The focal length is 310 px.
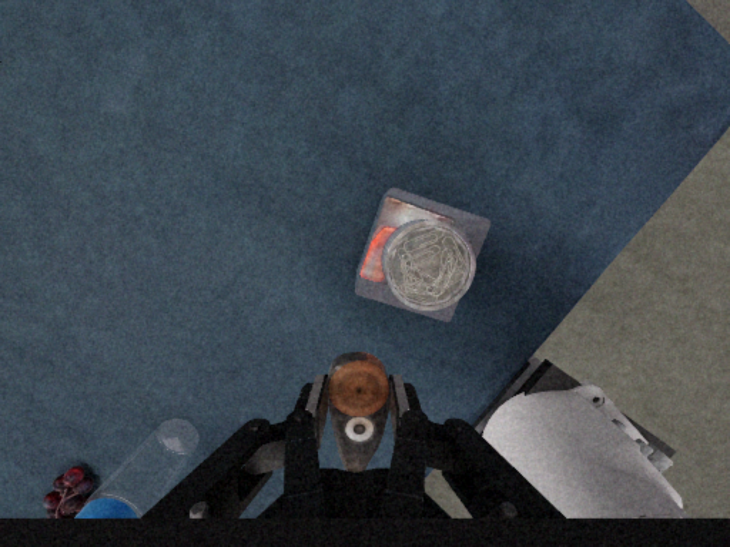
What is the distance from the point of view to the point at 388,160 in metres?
0.312

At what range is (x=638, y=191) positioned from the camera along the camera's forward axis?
0.323 metres

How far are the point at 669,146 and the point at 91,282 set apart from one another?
0.621 m

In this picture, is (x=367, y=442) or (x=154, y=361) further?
(x=154, y=361)

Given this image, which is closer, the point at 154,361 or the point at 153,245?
the point at 153,245

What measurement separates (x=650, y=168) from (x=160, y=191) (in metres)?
0.505

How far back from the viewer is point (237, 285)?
33.5 cm

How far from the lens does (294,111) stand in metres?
0.302

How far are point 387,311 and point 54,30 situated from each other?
0.414 meters

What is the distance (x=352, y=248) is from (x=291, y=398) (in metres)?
0.192

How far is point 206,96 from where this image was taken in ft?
0.978

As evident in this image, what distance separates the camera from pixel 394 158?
31.2cm

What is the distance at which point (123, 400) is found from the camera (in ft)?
1.181

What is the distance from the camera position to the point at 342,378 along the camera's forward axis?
0.583 ft

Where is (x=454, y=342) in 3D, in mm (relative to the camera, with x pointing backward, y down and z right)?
(-353, 79, 102)

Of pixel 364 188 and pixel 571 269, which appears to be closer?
pixel 364 188

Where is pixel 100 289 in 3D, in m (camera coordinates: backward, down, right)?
(-0.334, 0.018, -0.286)
